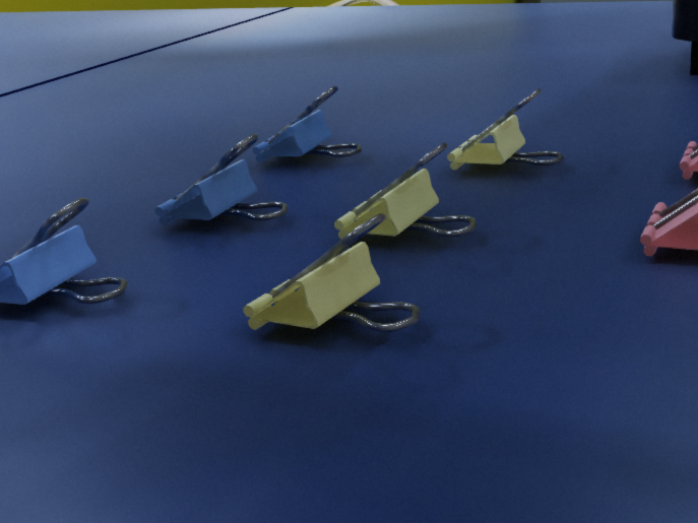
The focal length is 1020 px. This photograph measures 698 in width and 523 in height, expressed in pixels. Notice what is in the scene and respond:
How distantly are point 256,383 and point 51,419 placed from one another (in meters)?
0.021

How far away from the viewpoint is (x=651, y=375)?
0.338ft

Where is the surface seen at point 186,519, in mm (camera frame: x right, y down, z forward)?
(-14, 22, 86)

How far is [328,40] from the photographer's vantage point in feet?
1.131

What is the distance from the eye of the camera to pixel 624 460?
89mm

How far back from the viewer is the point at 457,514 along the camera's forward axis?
0.273 ft

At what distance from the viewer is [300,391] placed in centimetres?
10.6

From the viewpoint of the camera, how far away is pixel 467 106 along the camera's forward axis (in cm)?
23.2

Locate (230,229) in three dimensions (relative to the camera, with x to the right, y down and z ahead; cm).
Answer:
(-1.8, -0.5, 16.0)

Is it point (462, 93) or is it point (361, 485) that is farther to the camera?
point (462, 93)

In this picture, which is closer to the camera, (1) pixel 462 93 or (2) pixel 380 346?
(2) pixel 380 346

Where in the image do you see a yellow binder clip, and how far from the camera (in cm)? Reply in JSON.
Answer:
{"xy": [325, 297], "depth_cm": 11.7}

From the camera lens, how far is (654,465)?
87mm

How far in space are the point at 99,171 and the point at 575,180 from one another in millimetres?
91

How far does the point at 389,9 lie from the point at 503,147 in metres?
0.253

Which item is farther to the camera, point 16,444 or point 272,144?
point 272,144

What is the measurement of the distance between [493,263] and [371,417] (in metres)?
0.043

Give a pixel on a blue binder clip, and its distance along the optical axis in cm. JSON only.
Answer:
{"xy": [229, 191], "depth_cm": 16.3}

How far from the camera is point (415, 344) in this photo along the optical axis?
0.115m
